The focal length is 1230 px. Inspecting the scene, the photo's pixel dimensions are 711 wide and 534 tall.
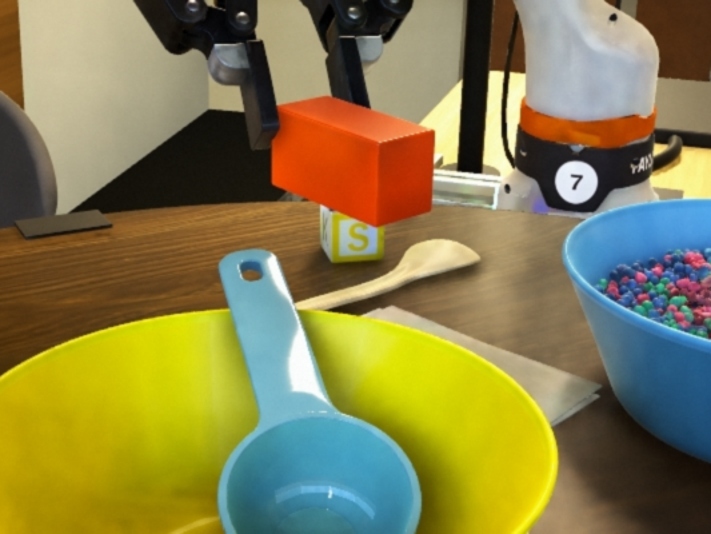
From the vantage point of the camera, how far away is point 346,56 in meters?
0.47

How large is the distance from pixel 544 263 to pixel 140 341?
303 millimetres

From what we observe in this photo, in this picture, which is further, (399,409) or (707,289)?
(707,289)

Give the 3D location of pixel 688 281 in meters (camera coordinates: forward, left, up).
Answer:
(0.530, -0.144, -0.006)

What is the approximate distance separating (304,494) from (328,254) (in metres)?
0.27

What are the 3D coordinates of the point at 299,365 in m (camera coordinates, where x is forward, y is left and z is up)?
(0.407, 0.019, -0.033)

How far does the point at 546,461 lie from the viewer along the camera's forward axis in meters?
0.35

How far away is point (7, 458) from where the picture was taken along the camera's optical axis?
373mm

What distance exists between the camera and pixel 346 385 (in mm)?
431

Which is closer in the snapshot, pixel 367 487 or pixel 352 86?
pixel 367 487

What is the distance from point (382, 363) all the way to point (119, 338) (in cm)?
9.1

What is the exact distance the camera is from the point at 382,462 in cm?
39.4

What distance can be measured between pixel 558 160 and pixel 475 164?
473 millimetres

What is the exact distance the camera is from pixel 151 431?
0.42 meters

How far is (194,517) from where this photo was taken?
42.1 cm

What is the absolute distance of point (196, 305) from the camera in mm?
604

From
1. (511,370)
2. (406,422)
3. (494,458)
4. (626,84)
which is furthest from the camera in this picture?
(626,84)

